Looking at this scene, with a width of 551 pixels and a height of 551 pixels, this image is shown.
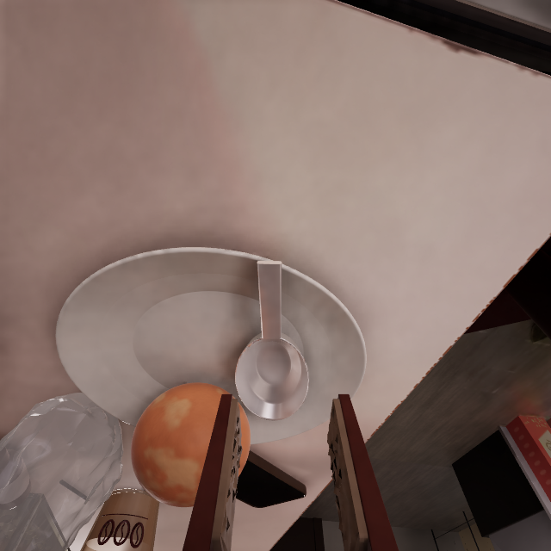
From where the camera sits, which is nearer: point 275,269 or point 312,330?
point 275,269

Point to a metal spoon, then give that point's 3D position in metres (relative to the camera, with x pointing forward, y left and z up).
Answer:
(275, 360), at (0.217, 0.000, -0.059)

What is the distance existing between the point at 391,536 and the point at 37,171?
0.190 metres

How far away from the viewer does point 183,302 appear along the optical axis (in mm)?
188

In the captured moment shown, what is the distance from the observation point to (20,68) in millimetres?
122

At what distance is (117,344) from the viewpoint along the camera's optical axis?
0.673 feet

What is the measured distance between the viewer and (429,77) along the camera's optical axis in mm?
124

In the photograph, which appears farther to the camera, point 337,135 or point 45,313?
point 45,313

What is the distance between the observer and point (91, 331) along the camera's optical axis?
0.190 meters

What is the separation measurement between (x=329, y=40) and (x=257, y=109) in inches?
1.41

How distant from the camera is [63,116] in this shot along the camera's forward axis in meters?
0.132

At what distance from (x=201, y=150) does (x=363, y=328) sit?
0.480 feet

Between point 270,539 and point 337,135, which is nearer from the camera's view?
point 337,135

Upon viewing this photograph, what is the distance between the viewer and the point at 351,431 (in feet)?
0.309

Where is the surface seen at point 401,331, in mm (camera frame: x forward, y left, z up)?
(210, -84, -37)

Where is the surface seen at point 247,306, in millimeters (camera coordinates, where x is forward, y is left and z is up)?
(190, 17, -19)

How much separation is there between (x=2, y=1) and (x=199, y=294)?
0.458ft

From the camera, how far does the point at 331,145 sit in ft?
0.458
